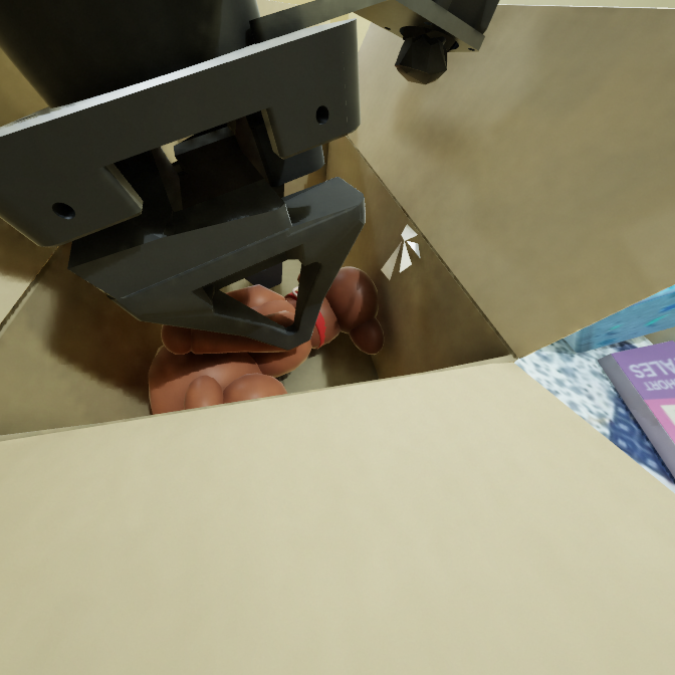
The image puts pixel column 558, row 10 at a depth of 75 millimetres.
A straight line from pixel column 327, row 40 to pixel column 483, row 397 would be 78 millimetres long.
Of pixel column 483, row 397 and pixel column 437, row 619, the camera is farther from pixel column 483, row 397.
